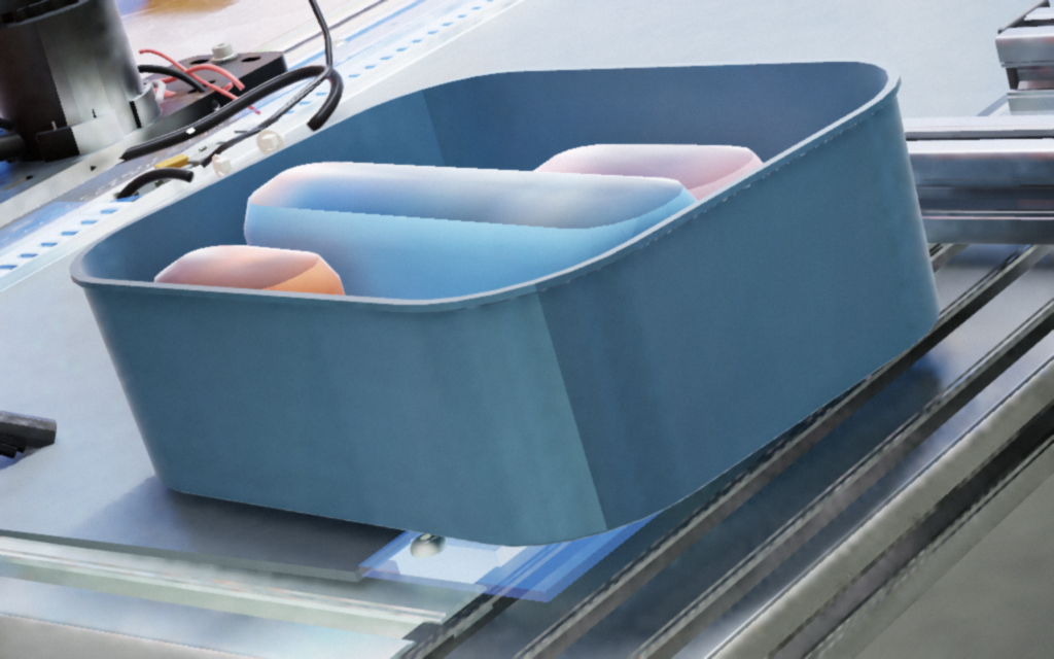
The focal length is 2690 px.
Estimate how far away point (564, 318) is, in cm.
63.8
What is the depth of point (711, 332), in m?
0.664
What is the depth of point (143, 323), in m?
0.742
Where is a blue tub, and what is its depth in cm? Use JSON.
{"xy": [559, 406], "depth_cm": 64.5}
